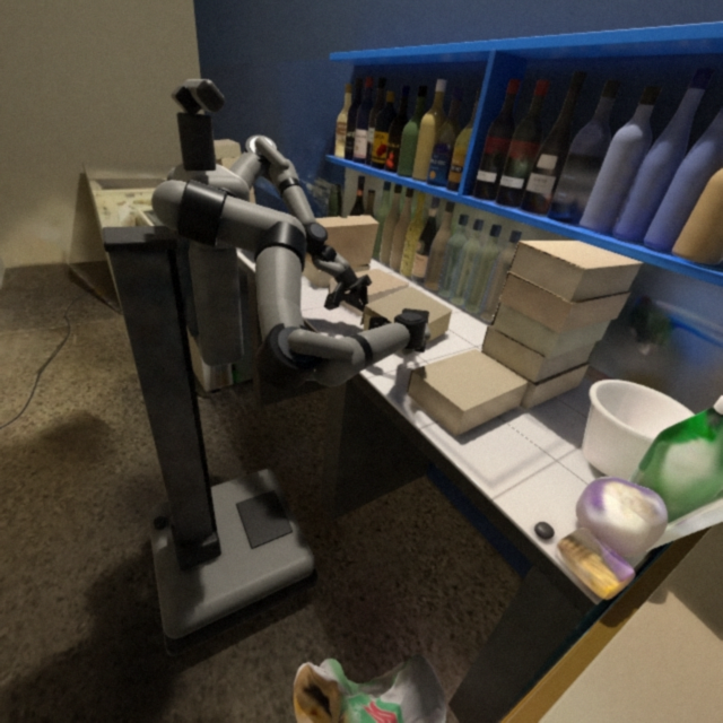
[request] Along the viewing direction, how far away is the frosted bottle at column 633, row 139 in cm?
[reply] 82.4 cm.
[request] Less than 40 cm between the lens and the red wine bottle at column 545, row 191?
[reply] No.
[request] Depth reading at the dark bottle at column 373, row 113 in cm?
[reply] 151.8 cm.
[request] How far is the dark bottle at column 373, row 113 located from the frosted bottle at column 633, row 139 in cm?
[reply] 100.7 cm.
[request] The red wine bottle at column 545, row 191 and the box at column 517, row 358: distance in cm?
[reply] 47.3 cm.
[request] how far the surface at column 116, row 233 from the surface at column 288, row 525
I need it in cm.
[reply] 107.6 cm.
